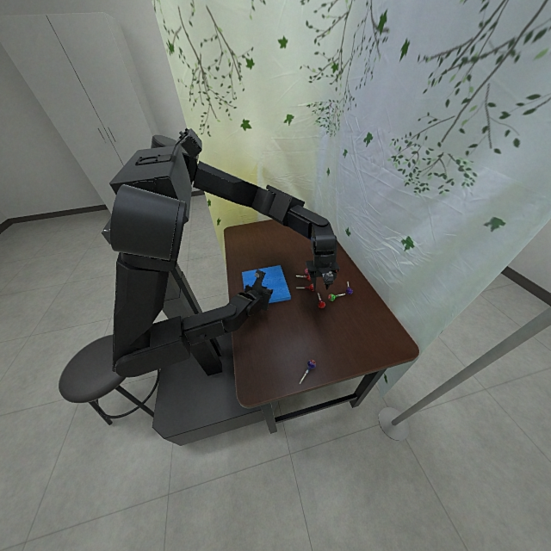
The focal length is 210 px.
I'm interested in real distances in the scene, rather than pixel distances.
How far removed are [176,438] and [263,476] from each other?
0.460 metres

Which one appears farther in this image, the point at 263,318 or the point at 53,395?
the point at 53,395

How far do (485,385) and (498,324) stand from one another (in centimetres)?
55.7

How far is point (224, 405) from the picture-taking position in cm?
104.5

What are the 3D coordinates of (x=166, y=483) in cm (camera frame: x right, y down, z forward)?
(-53.1, 101.3, 103.1)

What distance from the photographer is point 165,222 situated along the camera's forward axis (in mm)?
363

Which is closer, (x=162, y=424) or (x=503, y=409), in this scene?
(x=162, y=424)

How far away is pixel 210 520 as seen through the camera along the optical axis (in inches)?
36.94

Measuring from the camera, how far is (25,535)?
93.5 cm

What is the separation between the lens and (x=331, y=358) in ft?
2.233

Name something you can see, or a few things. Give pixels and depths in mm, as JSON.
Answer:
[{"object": "stool", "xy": [95, 366], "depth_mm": 990}]

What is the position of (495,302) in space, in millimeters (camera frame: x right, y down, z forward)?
(1743, 215, 1676)

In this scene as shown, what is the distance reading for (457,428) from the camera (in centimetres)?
112.3

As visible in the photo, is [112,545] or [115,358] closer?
[115,358]

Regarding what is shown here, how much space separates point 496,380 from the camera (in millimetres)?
1279

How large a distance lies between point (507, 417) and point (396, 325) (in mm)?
1088

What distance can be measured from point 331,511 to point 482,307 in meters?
1.734

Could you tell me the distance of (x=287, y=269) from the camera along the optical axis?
3.267 ft
